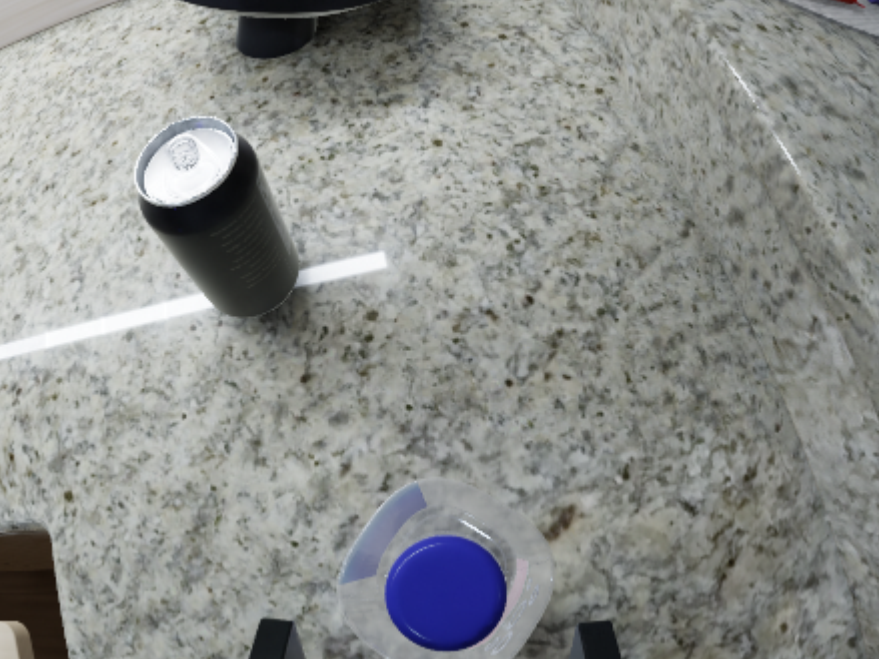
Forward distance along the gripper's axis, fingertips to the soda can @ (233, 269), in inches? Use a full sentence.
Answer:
The remaining forward travel before the fingers are even with the soda can @ (233, 269) is 7.5 inches.
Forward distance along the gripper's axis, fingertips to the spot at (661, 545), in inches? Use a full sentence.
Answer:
The remaining forward travel before the fingers are even with the spot at (661, 545) is 5.8 inches.
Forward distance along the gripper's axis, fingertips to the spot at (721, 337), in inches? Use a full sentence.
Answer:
The remaining forward travel before the fingers are even with the spot at (721, 337) is 9.3 inches.
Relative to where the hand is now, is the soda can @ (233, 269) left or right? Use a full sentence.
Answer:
Aligning the TCP with the soda can @ (233, 269) requires a shift to the left.
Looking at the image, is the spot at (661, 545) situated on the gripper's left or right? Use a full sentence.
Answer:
To bring the tool in line with the spot at (661, 545), nudge it right.
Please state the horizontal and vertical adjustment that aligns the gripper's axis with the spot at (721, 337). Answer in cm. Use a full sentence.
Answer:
To center the spot at (721, 337) on the tool axis, the gripper moves 17.6 centimetres right and 2.5 centimetres down.
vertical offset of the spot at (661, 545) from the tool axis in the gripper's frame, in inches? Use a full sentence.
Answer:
The up/down offset of the spot at (661, 545) from the tool axis, in the gripper's frame, is 4.6 inches down.
